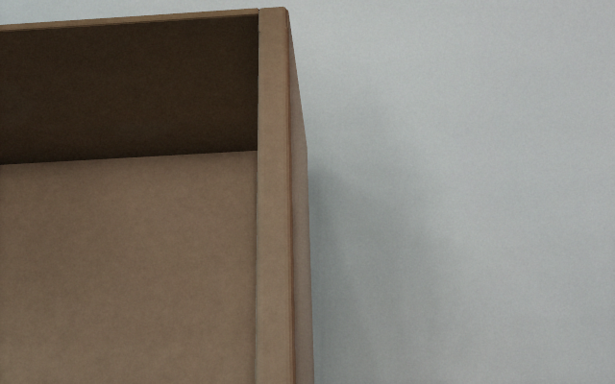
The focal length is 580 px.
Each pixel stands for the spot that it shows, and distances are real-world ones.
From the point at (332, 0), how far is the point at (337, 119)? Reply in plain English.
~51 mm
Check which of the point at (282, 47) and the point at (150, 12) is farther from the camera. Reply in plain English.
The point at (150, 12), I'd say.
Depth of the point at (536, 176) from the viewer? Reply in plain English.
Maybe 174 mm.
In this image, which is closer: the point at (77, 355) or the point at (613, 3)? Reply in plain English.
It looks like the point at (77, 355) is nearer.
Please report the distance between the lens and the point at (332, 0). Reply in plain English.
Depth: 209 mm.
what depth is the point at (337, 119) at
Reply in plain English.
It's roughly 187 mm from the lens.
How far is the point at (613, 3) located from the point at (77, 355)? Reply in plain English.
It's about 205 mm.
